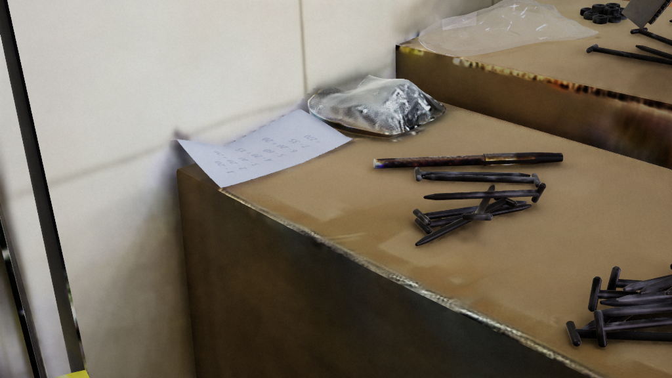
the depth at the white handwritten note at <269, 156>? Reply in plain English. About 65.9cm from the camera.
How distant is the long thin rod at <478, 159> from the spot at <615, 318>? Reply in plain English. They're about 22.6cm apart.
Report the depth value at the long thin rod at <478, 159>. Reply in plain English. The camera is 64.3cm from the long thin rod at <478, 159>.
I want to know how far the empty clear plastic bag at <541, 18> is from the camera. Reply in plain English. Depth: 81.1cm.
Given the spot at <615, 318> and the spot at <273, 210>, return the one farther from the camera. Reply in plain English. My answer is the spot at <273, 210>.
